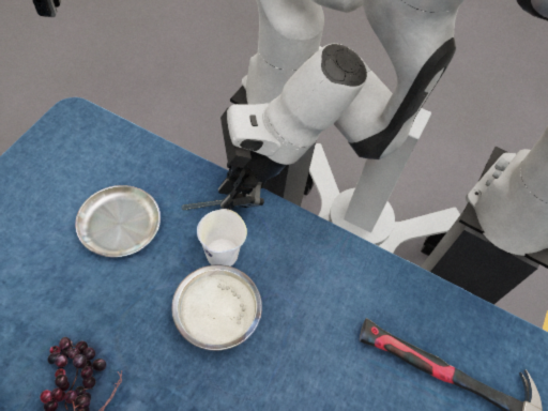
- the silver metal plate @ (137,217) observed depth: 91.9 centimetres.
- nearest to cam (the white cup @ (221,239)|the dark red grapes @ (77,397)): The dark red grapes.
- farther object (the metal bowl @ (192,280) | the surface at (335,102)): The metal bowl @ (192,280).
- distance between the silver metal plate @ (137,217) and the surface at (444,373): 55.8 centimetres.
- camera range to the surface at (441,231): 156.5 centimetres.
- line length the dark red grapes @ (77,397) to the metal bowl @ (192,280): 22.8 centimetres.
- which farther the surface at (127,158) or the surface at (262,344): The surface at (127,158).
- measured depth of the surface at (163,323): 82.8 centimetres.
